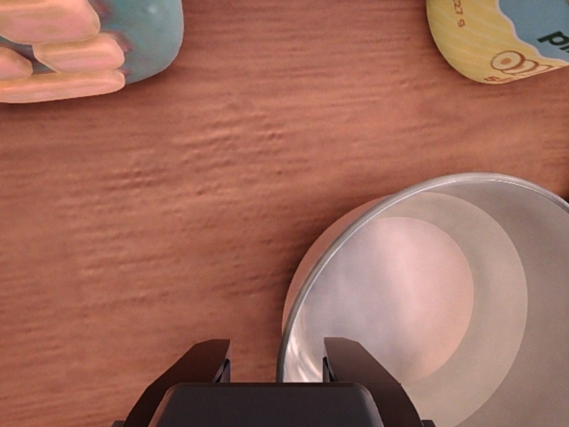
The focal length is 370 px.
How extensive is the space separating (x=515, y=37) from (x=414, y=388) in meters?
0.147

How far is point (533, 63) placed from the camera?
0.129 m

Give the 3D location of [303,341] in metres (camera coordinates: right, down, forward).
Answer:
(0.008, 0.054, 0.156)

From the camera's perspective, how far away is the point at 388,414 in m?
0.077

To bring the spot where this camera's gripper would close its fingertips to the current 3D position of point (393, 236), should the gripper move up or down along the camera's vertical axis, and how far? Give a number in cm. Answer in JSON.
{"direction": "up", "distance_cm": 4.0}

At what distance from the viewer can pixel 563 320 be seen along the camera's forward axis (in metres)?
0.143

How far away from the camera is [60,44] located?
7.8cm

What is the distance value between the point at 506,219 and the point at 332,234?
0.236 ft

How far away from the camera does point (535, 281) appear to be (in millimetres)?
150

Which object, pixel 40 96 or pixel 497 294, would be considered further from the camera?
pixel 497 294

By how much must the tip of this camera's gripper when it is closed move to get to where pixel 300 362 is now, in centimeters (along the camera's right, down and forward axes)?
(0.9, 1.2, 3.5)

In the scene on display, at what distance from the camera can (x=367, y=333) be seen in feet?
0.532

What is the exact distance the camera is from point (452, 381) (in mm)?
170

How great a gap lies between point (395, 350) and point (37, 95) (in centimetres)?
16.5

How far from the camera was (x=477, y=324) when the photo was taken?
17.1 cm

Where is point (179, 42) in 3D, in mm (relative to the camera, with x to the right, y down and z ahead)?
(-28, -46, 99)

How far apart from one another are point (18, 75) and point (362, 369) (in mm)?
111

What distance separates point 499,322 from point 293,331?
0.094 meters

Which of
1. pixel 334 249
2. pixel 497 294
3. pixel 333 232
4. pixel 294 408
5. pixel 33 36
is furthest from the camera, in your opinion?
pixel 497 294

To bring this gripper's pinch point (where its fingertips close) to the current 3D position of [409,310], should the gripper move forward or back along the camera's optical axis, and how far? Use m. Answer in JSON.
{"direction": "forward", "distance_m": 0.046}

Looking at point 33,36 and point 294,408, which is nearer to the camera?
point 294,408

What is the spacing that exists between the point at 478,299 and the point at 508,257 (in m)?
0.026

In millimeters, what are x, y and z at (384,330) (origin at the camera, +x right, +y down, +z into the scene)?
(44, 52, 164)

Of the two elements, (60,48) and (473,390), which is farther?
(473,390)

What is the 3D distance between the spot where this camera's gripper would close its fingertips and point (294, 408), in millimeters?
78

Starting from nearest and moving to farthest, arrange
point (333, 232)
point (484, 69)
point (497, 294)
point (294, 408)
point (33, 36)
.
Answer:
point (294, 408), point (33, 36), point (333, 232), point (484, 69), point (497, 294)

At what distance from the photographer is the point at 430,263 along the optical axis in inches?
6.45
